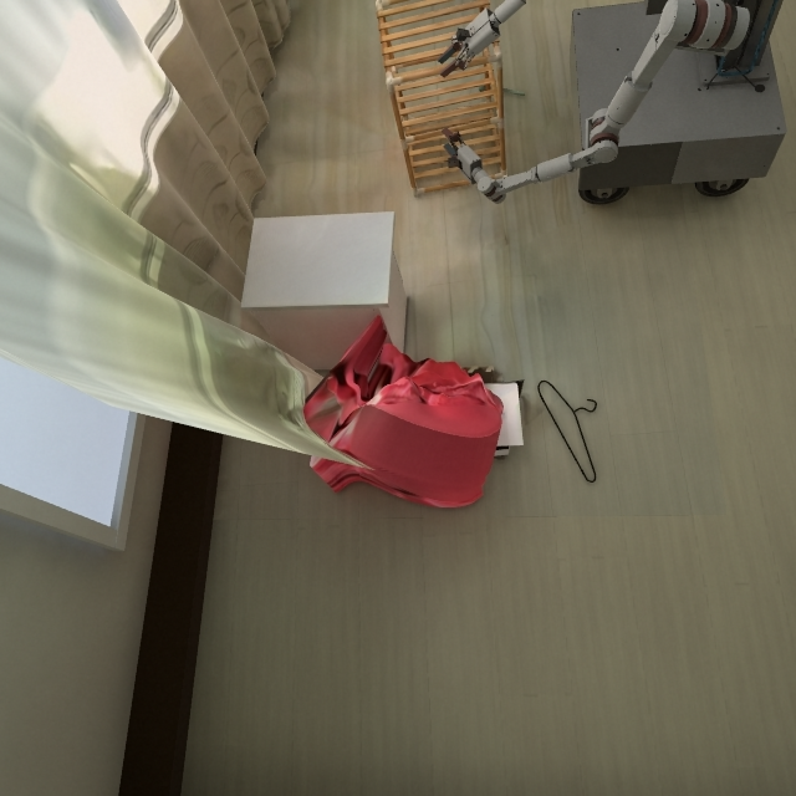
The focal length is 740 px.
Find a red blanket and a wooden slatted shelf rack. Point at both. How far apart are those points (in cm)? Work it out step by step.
Red blanket: at (382, 392), depth ≈ 204.7 cm
Wooden slatted shelf rack: at (393, 80), depth ≈ 216.9 cm
Offset across the image ≈ 91.9 cm
Depth offset = 216.9 - 204.7 = 12.2 cm
Total distance = sqrt(offset across the image^2 + depth offset^2) = sqrt(91.9^2 + 12.2^2) = 92.7 cm
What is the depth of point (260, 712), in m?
2.108
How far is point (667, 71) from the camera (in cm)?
222.0
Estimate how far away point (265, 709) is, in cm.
210.8
